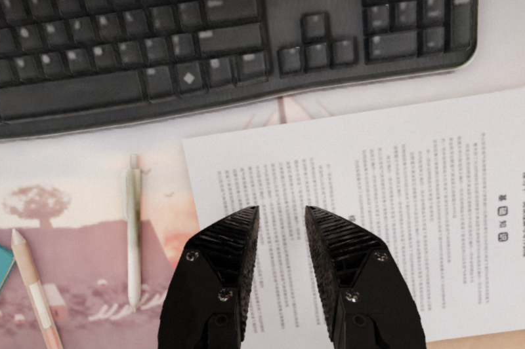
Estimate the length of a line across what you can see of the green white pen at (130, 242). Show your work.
Actual span ≈ 13.6 cm
Endpoints: (130, 154), (130, 306)
Apparent span = 306 − 154 = 152 px
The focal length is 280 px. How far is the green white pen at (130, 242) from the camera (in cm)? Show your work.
Depth = focal length × actual span / apparent span = 280 × 13.6 / 152 = 25.1 cm
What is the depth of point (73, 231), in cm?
24.6
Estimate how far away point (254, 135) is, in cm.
22.2
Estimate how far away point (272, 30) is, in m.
0.20
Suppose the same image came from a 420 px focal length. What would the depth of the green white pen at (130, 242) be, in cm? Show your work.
Depth = focal length × actual span / apparent span = 420 × 13.6 / 152 = 37.6 cm
